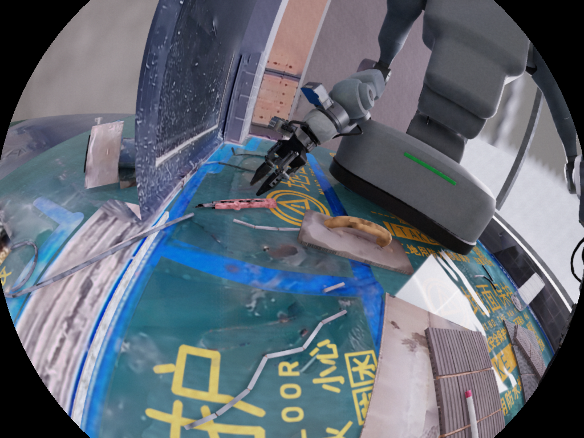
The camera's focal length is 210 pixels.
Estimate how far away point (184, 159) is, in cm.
45.1
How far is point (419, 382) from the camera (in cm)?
18.9
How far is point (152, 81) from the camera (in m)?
0.20
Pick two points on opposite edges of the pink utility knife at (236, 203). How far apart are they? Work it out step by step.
Actual size ≈ 17.9 cm
Edge pixels: (196, 205), (277, 203)
Apparent size = sqrt((277 - 196)^2 + (205 - 203)^2) = 81 px
